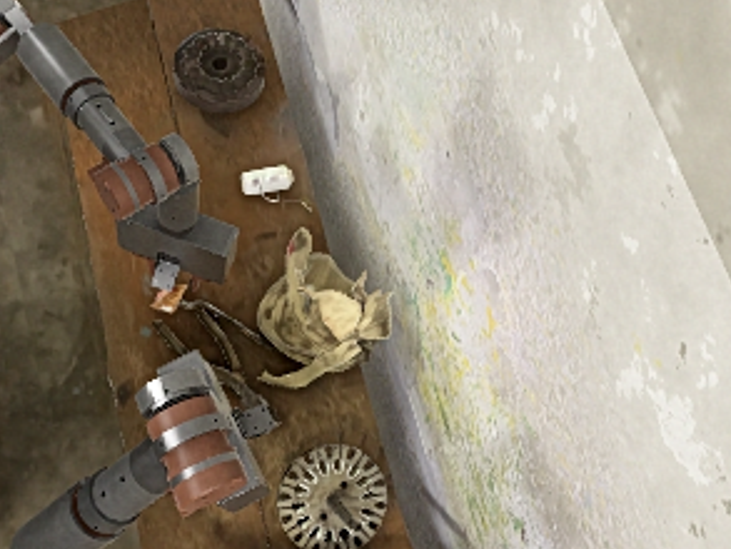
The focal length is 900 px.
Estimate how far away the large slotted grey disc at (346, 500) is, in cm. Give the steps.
True span ≈ 13.8 cm
Opposite edges: (276, 500), (386, 500)
Span in the image = 386 - 276 = 110 px
Depth = focal length · true span / span in the image = 900 · 13.8 / 110 = 112.9 cm
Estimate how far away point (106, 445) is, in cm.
161.2
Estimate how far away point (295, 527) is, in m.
1.110
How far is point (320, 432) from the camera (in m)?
1.194
